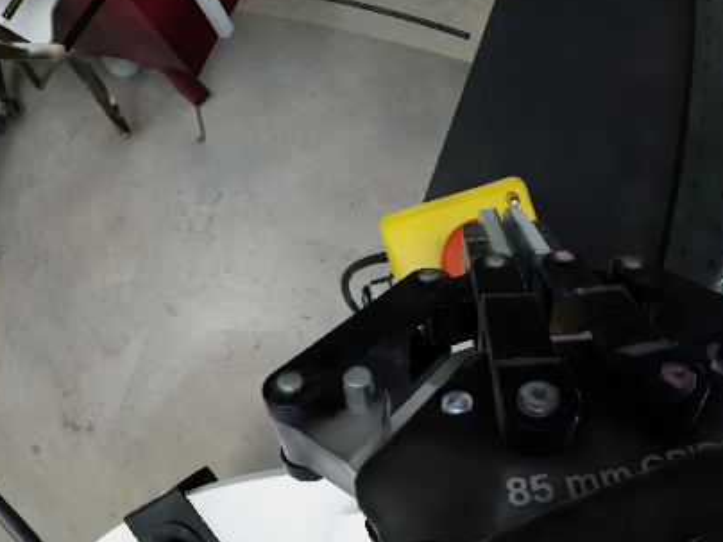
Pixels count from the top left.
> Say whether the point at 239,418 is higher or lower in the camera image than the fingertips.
lower
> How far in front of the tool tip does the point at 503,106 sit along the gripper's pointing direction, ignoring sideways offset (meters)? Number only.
0.156
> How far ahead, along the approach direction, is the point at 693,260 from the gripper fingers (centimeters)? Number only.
8.1
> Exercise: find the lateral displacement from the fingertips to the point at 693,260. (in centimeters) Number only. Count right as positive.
15.6
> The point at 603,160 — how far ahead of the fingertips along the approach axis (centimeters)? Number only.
13.4
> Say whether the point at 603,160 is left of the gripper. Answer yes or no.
no
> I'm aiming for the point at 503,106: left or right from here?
right
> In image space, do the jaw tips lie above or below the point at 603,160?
below
